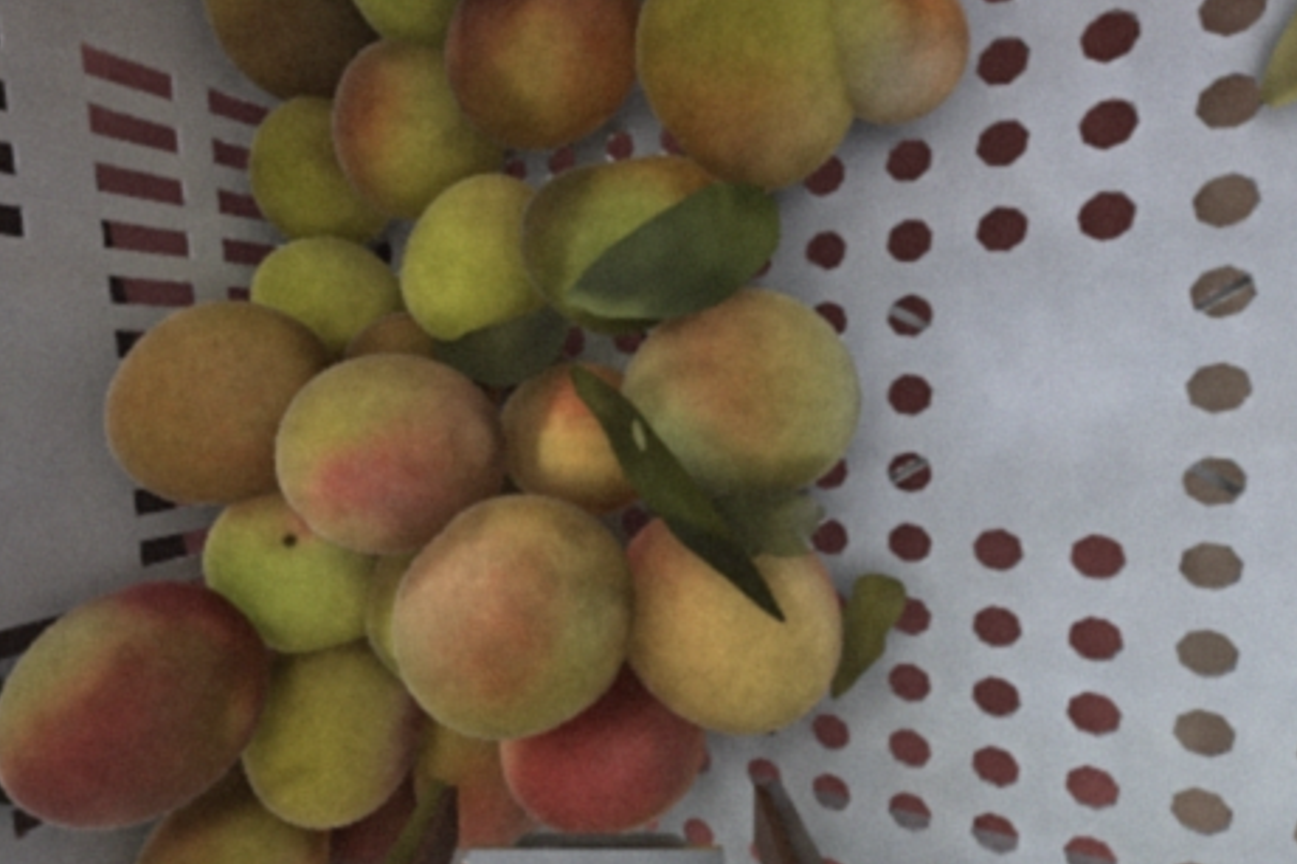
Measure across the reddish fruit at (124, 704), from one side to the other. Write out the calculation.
Physical size ~ 5.7 cm
Edges: (48, 628), (207, 787)
Size in the image = sqrt((207 - 48)**2 + (787 - 628)**2) = 225 px
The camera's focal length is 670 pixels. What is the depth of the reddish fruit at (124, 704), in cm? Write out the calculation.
Distance = focal length * physical size / size in the image = 670 * 5.7 / 225 = 17.0 cm
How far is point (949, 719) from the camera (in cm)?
18.2
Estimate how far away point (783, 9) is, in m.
0.144
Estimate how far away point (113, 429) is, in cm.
18.1
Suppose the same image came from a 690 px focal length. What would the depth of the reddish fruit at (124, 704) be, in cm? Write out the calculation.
Distance = focal length * physical size / size in the image = 690 * 5.7 / 225 = 17.5 cm
